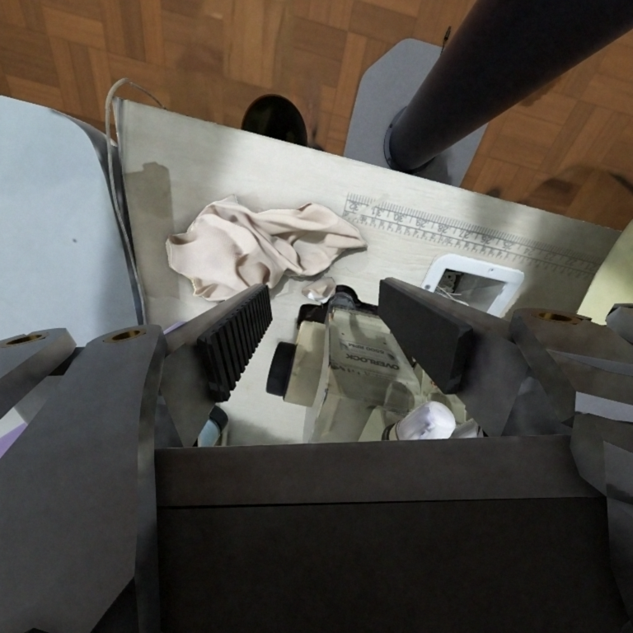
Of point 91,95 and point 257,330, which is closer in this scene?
point 257,330

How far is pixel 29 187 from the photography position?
23.4cm

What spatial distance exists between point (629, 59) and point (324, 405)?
4.847 ft

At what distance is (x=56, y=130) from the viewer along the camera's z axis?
0.688 feet

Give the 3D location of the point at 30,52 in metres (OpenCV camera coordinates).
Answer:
(-1.069, -0.989, 0.738)

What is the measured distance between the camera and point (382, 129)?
2.444ft

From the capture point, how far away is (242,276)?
22.1 cm

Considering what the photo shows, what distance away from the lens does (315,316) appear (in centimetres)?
29.9

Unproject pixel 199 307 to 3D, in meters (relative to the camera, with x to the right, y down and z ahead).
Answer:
(-0.164, -0.012, 0.277)

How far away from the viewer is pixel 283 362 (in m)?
0.20

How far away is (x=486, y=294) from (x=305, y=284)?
0.778 ft

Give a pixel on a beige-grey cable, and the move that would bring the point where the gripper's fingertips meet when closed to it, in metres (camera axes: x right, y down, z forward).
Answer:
(108,134), offset (-0.203, -0.163, 0.075)

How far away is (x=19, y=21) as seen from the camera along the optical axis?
0.71 m

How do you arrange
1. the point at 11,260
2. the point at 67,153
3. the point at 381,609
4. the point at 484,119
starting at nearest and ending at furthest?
the point at 381,609 < the point at 67,153 < the point at 11,260 < the point at 484,119

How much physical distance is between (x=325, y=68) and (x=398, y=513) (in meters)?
1.14

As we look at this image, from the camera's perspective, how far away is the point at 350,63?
2.294ft

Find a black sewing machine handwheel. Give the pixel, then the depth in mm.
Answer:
(283, 358), 207 mm

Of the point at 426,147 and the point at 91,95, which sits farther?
the point at 91,95

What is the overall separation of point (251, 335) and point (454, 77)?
61.0 centimetres
